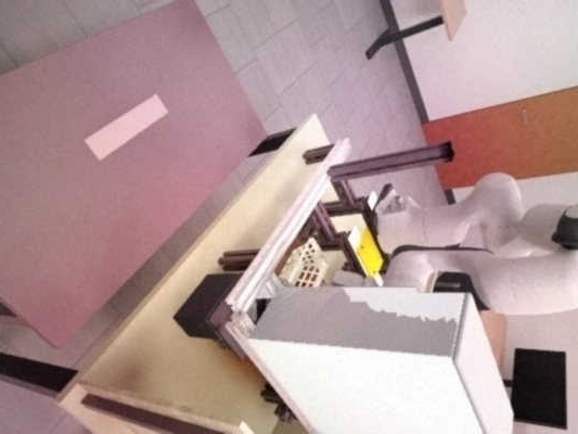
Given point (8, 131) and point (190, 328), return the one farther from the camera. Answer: point (190, 328)
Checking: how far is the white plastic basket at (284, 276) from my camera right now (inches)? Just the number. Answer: 41.7
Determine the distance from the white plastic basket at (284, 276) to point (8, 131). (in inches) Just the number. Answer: 25.4
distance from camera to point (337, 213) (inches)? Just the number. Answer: 53.4
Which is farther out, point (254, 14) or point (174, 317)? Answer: point (254, 14)
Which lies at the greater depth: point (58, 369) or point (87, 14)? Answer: point (87, 14)
